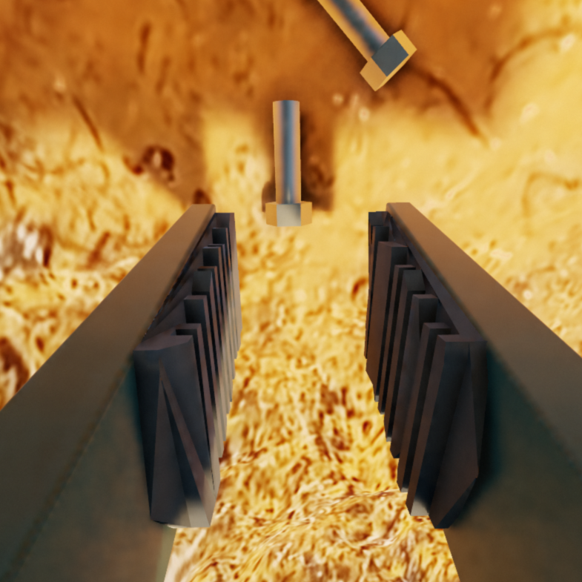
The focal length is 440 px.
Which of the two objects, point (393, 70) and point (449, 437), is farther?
point (393, 70)

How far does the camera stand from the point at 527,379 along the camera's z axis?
0.103 ft

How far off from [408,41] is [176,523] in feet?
0.317

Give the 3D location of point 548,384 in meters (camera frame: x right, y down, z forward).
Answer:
(0.019, 0.007, 0.031)

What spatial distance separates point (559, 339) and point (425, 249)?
0.022m

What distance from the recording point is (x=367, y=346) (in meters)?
0.071

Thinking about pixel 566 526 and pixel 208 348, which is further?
pixel 208 348

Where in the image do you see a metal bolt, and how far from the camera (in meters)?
[285,164], 0.101 meters

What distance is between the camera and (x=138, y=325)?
3.9cm

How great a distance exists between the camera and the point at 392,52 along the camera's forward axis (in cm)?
8.9

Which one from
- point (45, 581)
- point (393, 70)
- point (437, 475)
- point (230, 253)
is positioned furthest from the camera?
point (393, 70)

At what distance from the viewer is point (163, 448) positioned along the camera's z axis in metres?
0.038

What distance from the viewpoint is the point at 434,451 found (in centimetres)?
4.2

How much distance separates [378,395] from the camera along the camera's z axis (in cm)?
6.5

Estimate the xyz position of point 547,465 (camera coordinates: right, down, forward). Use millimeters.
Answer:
(16, 11, 27)

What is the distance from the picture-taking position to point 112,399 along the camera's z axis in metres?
0.031
